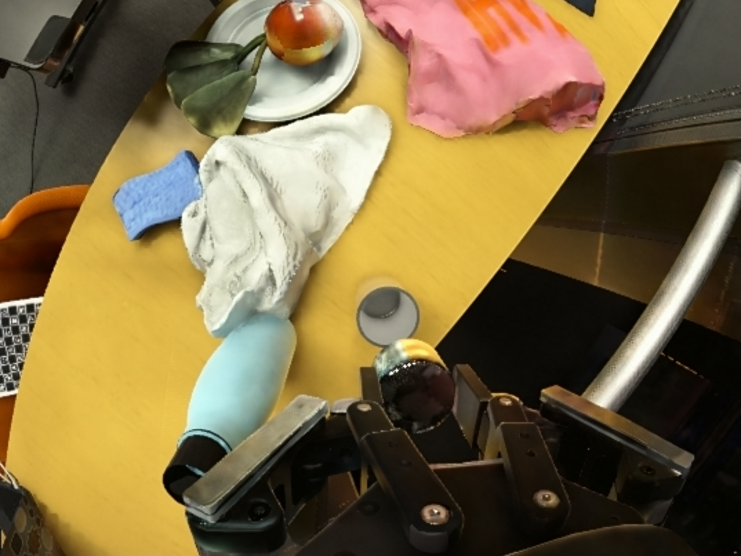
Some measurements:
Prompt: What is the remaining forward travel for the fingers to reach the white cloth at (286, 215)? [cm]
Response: 19.7

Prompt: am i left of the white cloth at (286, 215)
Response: No

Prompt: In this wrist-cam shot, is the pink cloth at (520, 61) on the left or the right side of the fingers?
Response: right

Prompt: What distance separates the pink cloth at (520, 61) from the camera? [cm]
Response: 30.6

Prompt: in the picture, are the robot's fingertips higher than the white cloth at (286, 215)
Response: No

